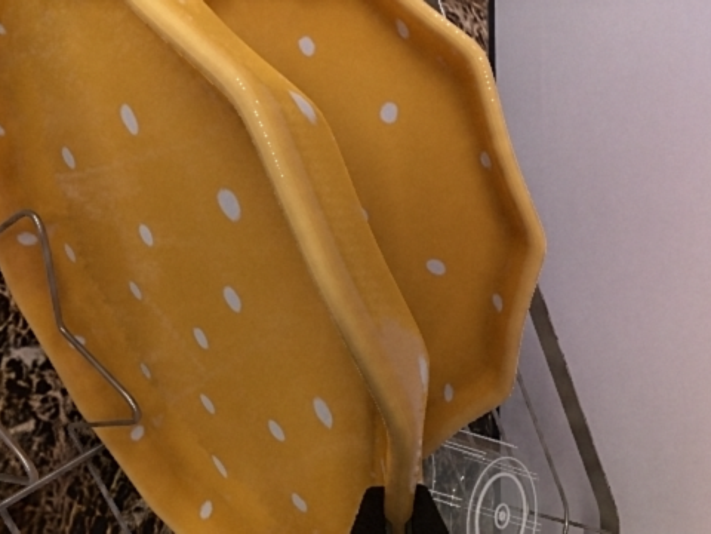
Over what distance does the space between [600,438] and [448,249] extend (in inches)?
11.95

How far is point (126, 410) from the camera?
0.695ft

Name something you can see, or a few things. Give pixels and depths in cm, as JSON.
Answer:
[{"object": "metal wire dish rack", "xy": [34, 479], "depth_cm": 15.2}]

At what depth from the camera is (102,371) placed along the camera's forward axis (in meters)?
0.173

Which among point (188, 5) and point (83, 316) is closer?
point (188, 5)

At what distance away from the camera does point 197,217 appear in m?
0.116

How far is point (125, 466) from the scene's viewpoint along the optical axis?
0.207 metres

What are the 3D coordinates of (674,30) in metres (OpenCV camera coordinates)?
(0.255, -0.189, 0.376)

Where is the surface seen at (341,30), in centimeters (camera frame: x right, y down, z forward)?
(-0.4, -7.4, 15.8)

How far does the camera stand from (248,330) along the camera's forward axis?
12.2 cm

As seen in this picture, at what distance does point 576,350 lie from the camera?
0.404 meters

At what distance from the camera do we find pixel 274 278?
0.342 ft

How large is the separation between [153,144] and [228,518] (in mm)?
135

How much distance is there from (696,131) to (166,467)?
404 mm

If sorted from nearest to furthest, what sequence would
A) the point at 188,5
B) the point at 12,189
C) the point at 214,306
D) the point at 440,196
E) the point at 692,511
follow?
the point at 188,5 < the point at 214,306 < the point at 440,196 < the point at 12,189 < the point at 692,511

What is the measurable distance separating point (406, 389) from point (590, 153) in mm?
417

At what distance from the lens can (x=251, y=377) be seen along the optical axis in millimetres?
131

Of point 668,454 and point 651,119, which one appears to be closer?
point 668,454
